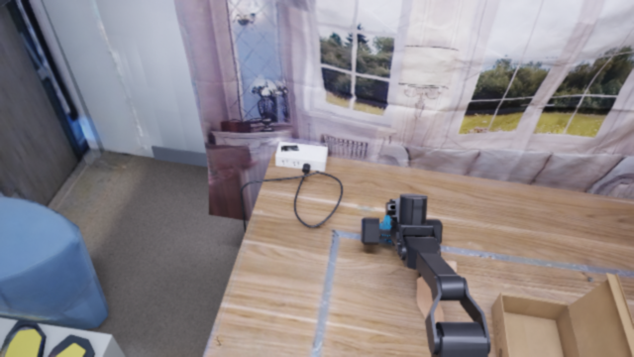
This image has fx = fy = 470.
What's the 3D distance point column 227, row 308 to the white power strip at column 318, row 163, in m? 0.47
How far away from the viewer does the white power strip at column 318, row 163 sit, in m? 1.30
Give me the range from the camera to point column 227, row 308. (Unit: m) 1.02
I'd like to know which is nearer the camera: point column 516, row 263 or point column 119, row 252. point column 516, row 263
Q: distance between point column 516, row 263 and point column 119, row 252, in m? 1.69
